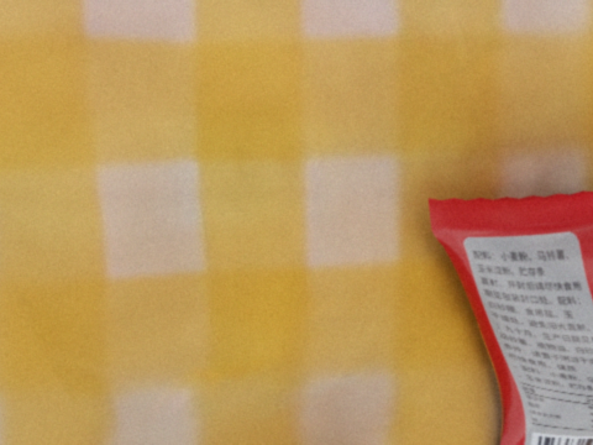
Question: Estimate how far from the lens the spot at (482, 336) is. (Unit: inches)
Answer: About 10.4 inches.

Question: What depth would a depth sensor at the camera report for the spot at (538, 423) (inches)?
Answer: About 10.4 inches.

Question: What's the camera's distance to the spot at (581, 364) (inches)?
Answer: About 9.8 inches.

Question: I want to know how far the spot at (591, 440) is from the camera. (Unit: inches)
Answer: About 10.5 inches.

